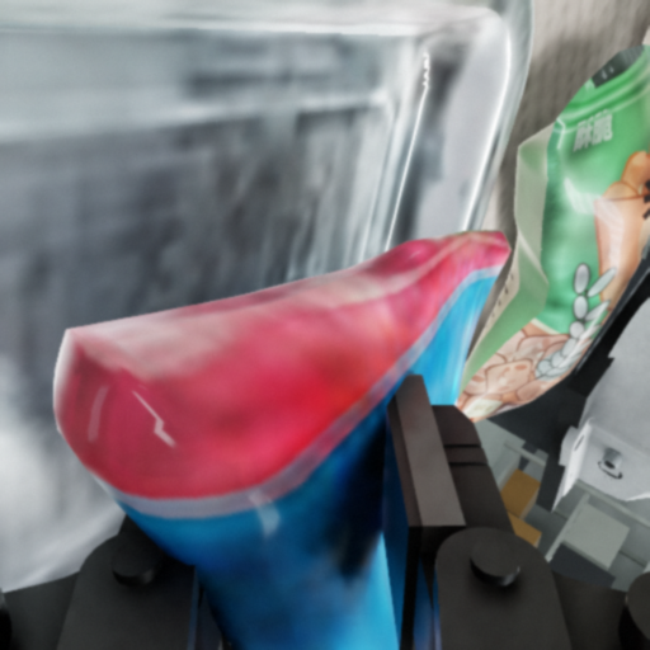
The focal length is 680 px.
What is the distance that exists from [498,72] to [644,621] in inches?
5.30

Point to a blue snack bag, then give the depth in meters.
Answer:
(254, 378), 0.073 meters

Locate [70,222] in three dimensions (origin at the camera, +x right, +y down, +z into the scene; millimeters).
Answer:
(-40, -16, 106)

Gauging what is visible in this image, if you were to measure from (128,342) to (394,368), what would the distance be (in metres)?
0.05

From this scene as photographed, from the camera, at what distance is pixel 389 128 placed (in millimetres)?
165

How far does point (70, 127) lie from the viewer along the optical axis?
9.9 cm

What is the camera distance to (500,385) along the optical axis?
0.943 ft

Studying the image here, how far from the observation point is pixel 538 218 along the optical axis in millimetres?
235

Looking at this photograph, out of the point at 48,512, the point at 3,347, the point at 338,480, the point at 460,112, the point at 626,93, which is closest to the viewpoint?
the point at 338,480

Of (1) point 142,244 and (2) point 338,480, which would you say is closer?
(2) point 338,480

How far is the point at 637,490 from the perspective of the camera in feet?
2.00

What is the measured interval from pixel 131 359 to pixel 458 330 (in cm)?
9.6

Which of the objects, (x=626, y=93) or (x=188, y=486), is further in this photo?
(x=626, y=93)

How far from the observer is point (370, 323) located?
0.10 meters

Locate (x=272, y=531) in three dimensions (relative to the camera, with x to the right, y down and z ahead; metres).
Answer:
(-0.006, 0.023, 0.075)

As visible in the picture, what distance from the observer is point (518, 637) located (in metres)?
0.06

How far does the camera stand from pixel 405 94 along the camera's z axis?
6.53 inches

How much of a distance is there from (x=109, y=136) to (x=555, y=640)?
3.55 inches
